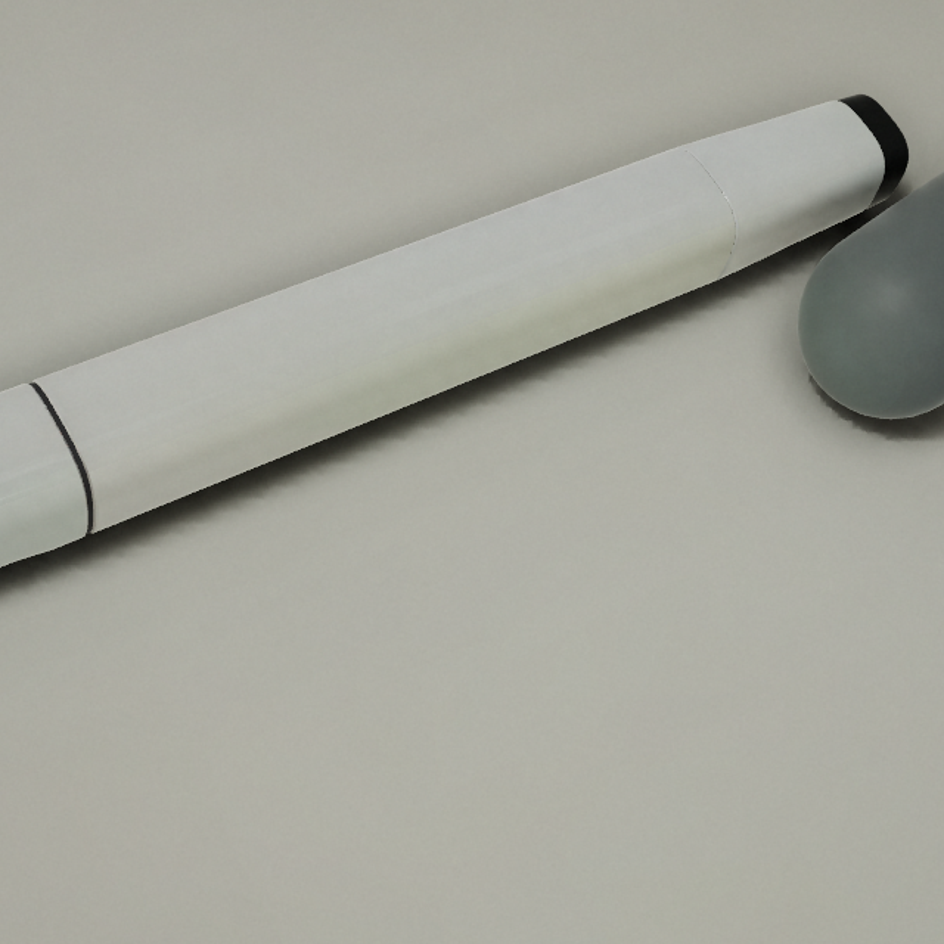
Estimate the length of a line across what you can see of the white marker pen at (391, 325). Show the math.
Physical span ≈ 1.7 cm
Edges: (365, 259), (420, 400)
Span in the image = √((420 - 365)² + (400 - 259)²) = 151 px
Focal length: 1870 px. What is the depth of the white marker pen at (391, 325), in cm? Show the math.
Distance = focal length × physical span / span in the image = 1870 × 1.7 / 151 = 21.1 cm
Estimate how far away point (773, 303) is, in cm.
24.2
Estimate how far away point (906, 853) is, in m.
0.207
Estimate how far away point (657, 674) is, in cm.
21.1
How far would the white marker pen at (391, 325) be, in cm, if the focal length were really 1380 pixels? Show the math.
Distance = focal length × physical span / span in the image = 1380 × 1.7 / 151 = 15.5 cm
